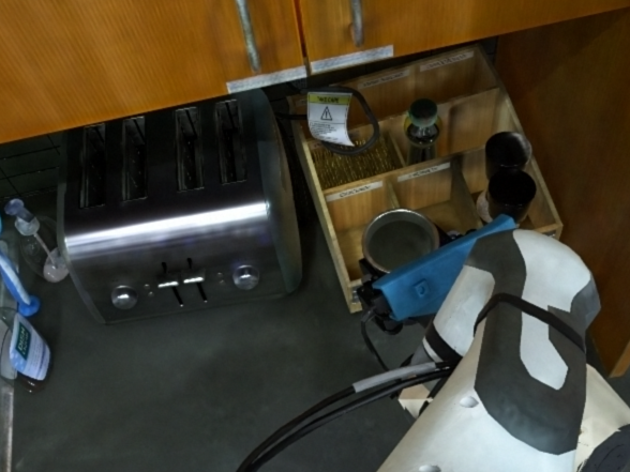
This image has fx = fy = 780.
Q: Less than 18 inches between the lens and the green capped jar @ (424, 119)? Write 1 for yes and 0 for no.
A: 0
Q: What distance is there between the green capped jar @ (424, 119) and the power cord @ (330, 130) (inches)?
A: 4.9 inches
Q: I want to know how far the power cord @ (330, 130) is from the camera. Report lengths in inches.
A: 40.9 inches
